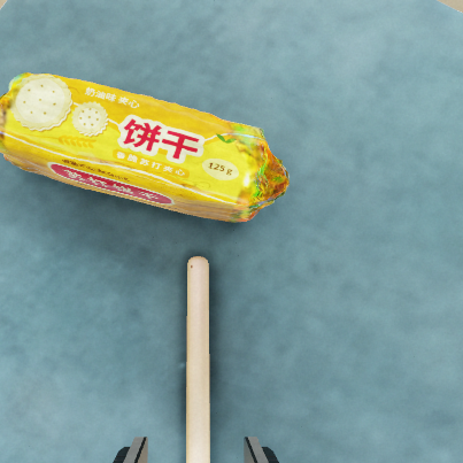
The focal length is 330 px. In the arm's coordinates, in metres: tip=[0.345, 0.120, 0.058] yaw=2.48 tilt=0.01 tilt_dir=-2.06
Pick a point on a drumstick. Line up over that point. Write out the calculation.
Drumstick: at (201, 454)
Where the gripper would land: (195, 435)
Offset right in the picture ≈ 0.004 m
Offset up in the picture ≈ -0.011 m
Picture right, in the arm's axes = (cos(yaw), sin(yaw)) = (cos(2.48), sin(2.48)) = (-0.789, 0.614)
Picture up, in the arm's axes = (-sin(yaw), cos(yaw)) = (-0.614, -0.789)
Move = offset right × picture right + offset up × picture up = 0.004 × (-0.789, 0.614) + (-0.011) × (-0.614, -0.789) = (0.004, 0.011) m
Target = tip + move = (0.345, 0.120) + (0.004, 0.011) = (0.349, 0.131) m
Length of the move = √(0.004² + 0.011²) = 0.012 m
Already lined up (within 0.02 m)? 0.012 < 0.02, so yes
